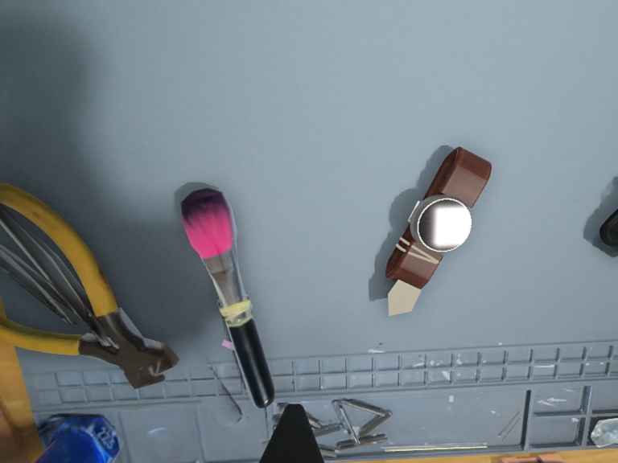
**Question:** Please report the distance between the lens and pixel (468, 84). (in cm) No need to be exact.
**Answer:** 14cm

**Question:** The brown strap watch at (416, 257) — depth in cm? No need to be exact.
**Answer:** 14cm

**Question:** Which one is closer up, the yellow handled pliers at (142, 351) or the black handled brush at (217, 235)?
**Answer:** the black handled brush

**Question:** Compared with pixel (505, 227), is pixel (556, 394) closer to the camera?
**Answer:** no

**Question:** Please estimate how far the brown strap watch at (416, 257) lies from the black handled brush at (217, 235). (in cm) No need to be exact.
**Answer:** 9cm

